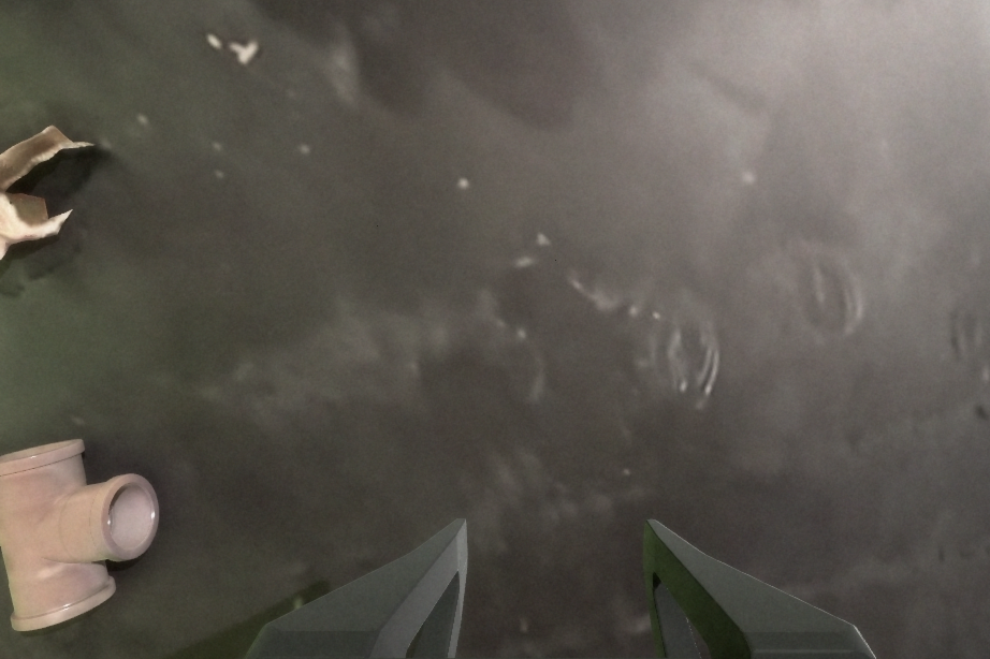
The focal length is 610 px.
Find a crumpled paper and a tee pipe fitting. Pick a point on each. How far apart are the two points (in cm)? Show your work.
Crumpled paper: at (25, 214), depth ≈ 25.5 cm
Tee pipe fitting: at (46, 537), depth ≈ 24.2 cm
Gap across the image ≈ 13.2 cm
Depth gap = 25.5 − 24.2 = 1.3 cm
Distance = √(gap across the image² + depth gap²) = √(13.2² + 1.3²) = 13.3 cm
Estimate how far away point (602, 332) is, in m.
0.269
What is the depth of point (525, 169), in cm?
26.5
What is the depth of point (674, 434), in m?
0.272
